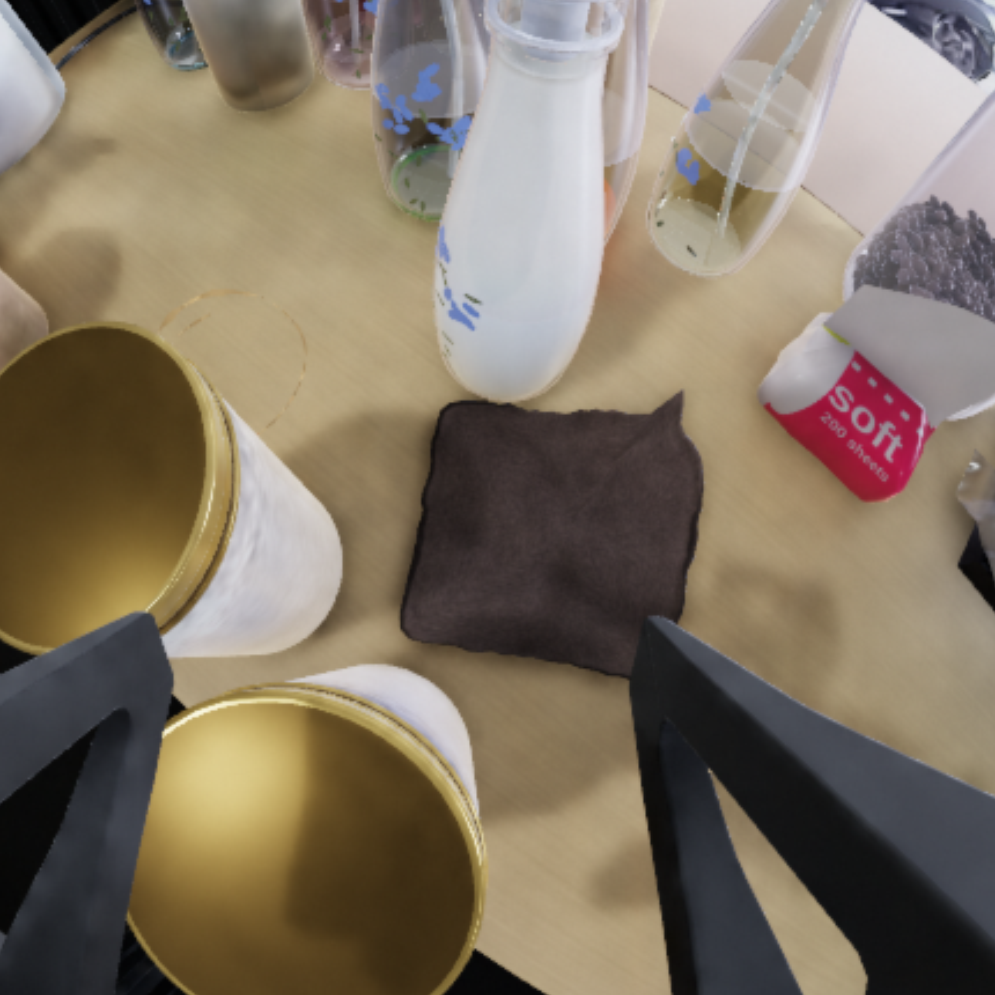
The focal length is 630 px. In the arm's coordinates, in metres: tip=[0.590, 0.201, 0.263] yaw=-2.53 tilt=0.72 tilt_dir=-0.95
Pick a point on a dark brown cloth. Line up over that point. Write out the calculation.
Dark brown cloth: at (600, 533)
Where the gripper would land: (437, 645)
Error right in the image ≈ 0.080 m
Error up in the image ≈ 0.054 m
Image right, in the arm's axes = (cos(yaw), sin(yaw)) = (cos(-2.53), sin(-2.53)) = (-0.819, -0.574)
Image up, in the arm's axes = (-sin(yaw), cos(yaw)) = (0.574, -0.819)
Move = error right × image right + error up × image up = 0.080 × (-0.819, -0.574) + 0.054 × (0.574, -0.819) = (-0.035, -0.090) m
Target = tip + move = (0.590, 0.201) + (-0.035, -0.090) = (0.555, 0.111) m
Length of the move = √((-0.035)² + (-0.090)²) = 0.097 m
Lined up to begin with (within 0.02 m)? 0.097 ≥ 0.02, so no
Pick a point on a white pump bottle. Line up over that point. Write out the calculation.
White pump bottle: at (528, 163)
Where the gripper would land: (437, 645)
Error right in the image ≈ 0.030 m
Error up in the image ≈ 0.134 m
Image right, in the arm's axes = (cos(yaw), sin(yaw)) = (cos(-2.53), sin(-2.53)) = (-0.819, -0.574)
Image up, in the arm's axes = (-sin(yaw), cos(yaw)) = (0.574, -0.819)
Move = error right × image right + error up × image up = 0.030 × (-0.819, -0.574) + 0.134 × (0.574, -0.819) = (0.052, -0.127) m
Target = tip + move = (0.590, 0.201) + (0.052, -0.127) = (0.642, 0.074) m
Length of the move = √(0.052² + (-0.127)²) = 0.137 m
Lined up to begin with (within 0.02 m)? 0.137 ≥ 0.02, so no
